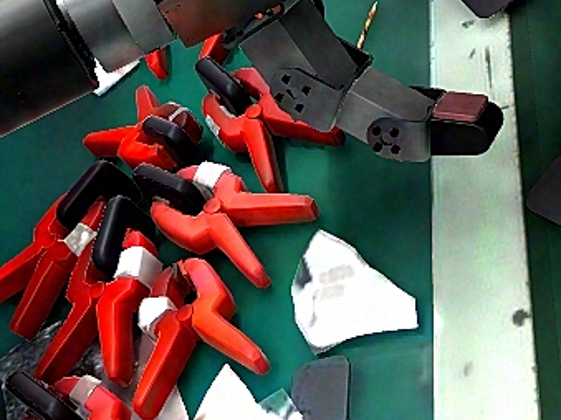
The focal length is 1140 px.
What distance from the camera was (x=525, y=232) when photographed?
19.51 inches

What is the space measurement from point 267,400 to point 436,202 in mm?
122

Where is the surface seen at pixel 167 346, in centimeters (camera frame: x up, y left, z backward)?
(-6.2, 5.1, -52.6)

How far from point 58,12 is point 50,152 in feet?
0.98

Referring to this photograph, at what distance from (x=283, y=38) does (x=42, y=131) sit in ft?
0.90

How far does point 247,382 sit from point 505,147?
163mm

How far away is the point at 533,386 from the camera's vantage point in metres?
0.44

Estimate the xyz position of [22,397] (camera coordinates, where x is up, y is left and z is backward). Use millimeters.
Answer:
(-83, 113, -517)

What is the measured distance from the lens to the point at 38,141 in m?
0.72

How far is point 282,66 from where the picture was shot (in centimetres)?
50.0

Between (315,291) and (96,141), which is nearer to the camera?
(315,291)

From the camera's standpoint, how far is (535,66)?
0.56m

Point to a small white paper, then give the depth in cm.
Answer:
[335, 293], 51.8 cm

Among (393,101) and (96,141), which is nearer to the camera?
(393,101)

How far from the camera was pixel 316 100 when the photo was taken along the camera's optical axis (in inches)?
19.59

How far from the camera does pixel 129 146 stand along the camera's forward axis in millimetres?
629

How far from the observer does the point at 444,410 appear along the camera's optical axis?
455 millimetres

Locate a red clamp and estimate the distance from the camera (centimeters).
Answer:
[268,207], 55.7 centimeters
